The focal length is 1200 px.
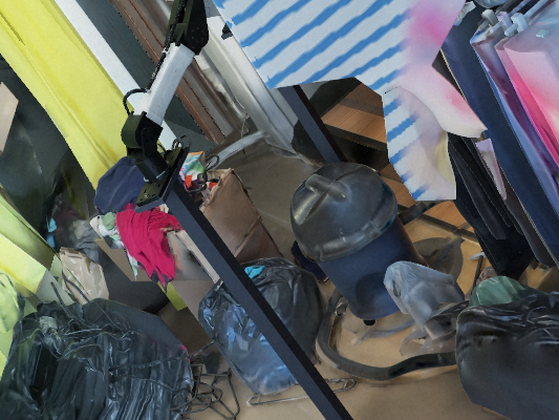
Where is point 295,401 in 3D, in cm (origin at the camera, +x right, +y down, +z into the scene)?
(4.6, 55.7, 349.8)

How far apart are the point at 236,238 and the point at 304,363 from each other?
2.358 feet

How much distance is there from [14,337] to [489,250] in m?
1.596

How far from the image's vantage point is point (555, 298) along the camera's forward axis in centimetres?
287.5

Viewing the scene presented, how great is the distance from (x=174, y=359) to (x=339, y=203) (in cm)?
75.1

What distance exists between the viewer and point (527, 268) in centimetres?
340.6

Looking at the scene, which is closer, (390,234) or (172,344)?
(390,234)

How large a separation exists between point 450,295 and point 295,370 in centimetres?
56.2

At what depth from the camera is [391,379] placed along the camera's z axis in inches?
131.44

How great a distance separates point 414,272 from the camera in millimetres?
3330

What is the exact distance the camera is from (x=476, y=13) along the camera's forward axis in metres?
2.504

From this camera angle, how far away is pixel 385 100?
8.062 ft

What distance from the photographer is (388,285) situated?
11.046ft

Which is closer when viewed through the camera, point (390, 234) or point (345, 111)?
point (390, 234)

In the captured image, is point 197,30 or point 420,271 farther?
point 420,271

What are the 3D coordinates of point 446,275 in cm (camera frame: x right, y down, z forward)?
(46.6, 18.3, 336.0)

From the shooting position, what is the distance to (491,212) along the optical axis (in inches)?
116.17
